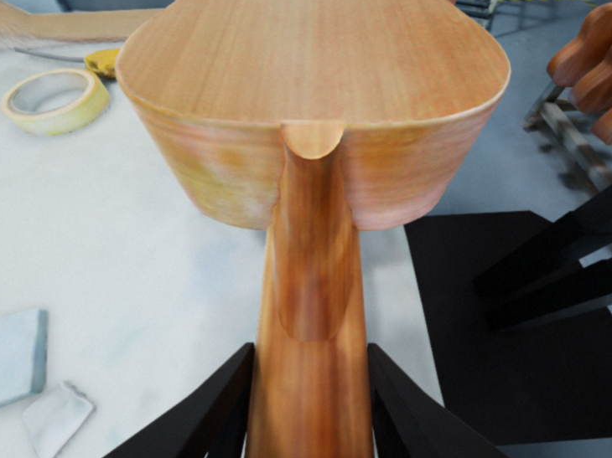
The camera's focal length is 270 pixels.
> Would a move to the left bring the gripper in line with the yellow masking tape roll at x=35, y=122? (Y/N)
Y
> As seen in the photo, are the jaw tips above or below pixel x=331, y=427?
above
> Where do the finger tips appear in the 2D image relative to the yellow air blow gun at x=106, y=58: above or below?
below
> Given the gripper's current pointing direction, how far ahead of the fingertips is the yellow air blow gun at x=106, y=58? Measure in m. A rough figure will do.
0.31 metres
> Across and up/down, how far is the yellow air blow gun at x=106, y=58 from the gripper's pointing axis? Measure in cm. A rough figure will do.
26 centimetres to the left and 17 centimetres up
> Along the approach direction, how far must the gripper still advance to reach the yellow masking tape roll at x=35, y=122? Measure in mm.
217 millimetres
